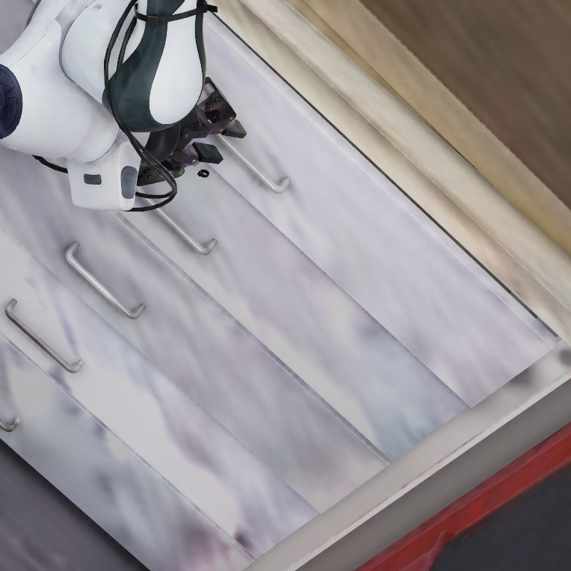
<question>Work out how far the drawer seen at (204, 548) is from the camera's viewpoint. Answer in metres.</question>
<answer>2.81 meters</answer>
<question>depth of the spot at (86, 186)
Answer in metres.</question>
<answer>2.22 meters</answer>
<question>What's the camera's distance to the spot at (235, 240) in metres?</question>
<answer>2.51 meters</answer>
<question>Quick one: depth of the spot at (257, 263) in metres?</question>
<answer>2.51 meters</answer>
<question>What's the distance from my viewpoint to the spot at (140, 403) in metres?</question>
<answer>2.71 meters</answer>
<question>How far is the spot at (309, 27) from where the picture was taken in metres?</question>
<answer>2.37 meters</answer>
